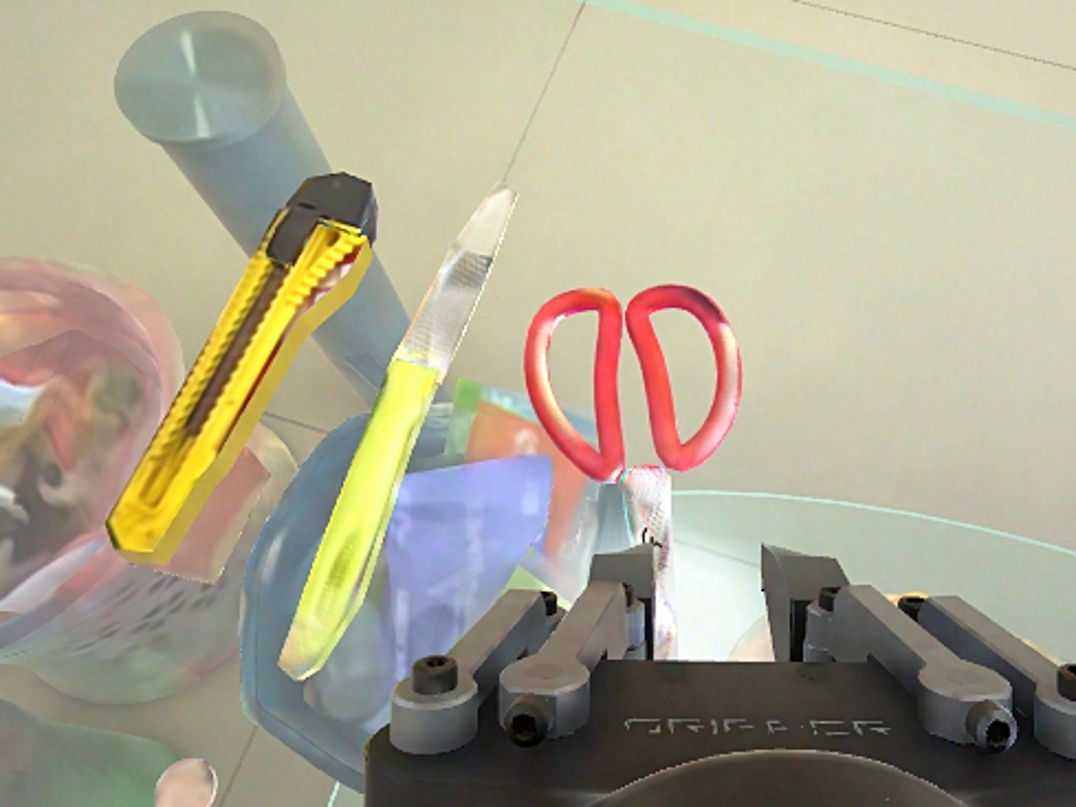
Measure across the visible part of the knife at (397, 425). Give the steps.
Actual size ≈ 18.0 cm
Edges: (300, 679), (486, 195)
Size in the image = sqrt((486 - 300)^2 + (679 - 195)^2) = 519 px
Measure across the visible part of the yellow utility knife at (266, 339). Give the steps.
Actual size ≈ 14.8 cm
Edges: (143, 562), (356, 178)
Size in the image = sqrt((356 - 143)^2 + (562 - 178)^2) = 439 px
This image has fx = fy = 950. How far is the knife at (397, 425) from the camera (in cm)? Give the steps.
Depth = focal length * actual size / size in the image = 950 * 18.0 / 519 = 32.9 cm
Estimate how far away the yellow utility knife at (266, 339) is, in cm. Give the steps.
Depth = focal length * actual size / size in the image = 950 * 14.8 / 439 = 32.0 cm
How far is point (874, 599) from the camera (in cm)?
14.6
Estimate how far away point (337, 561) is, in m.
0.30
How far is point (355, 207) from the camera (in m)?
0.35
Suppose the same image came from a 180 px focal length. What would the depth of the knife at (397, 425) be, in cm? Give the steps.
Depth = focal length * actual size / size in the image = 180 * 18.0 / 519 = 6.2 cm
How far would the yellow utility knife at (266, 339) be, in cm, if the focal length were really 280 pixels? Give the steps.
Depth = focal length * actual size / size in the image = 280 * 14.8 / 439 = 9.4 cm
